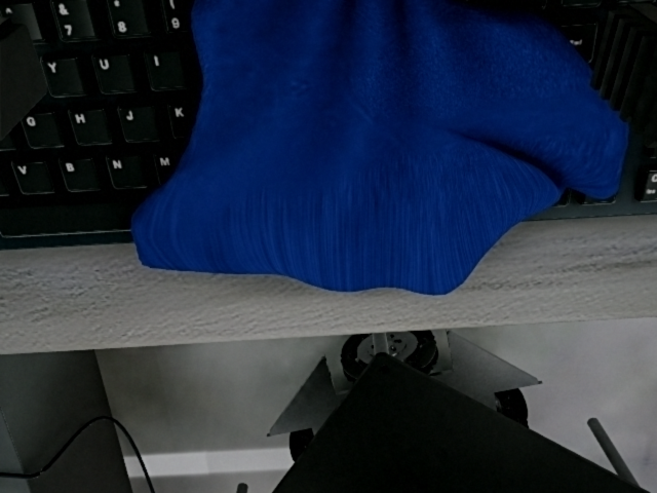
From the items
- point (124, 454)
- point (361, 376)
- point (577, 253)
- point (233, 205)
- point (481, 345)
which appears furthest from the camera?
point (124, 454)

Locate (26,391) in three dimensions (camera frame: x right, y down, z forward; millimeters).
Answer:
(-470, 226, 901)

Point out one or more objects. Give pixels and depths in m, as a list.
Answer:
- blue cloth (447,87): 0.198 m

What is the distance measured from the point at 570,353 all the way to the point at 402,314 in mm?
979

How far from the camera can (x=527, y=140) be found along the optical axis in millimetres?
216

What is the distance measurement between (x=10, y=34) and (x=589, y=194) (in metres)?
0.203

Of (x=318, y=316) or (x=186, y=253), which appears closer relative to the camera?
(x=186, y=253)

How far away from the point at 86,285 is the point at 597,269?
0.243 meters

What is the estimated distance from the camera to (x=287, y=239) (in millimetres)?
233

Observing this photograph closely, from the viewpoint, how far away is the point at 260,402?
1191mm

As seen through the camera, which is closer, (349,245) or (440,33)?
(440,33)

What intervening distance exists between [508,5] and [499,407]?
0.984 metres

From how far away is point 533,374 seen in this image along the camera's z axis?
115.8 cm

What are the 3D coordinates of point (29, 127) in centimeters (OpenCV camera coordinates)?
(-11.6, -4.6, 22.5)

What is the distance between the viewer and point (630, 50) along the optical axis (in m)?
0.083

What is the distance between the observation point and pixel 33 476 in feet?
2.904

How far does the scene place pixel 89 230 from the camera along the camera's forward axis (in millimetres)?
247

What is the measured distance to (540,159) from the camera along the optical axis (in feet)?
0.724
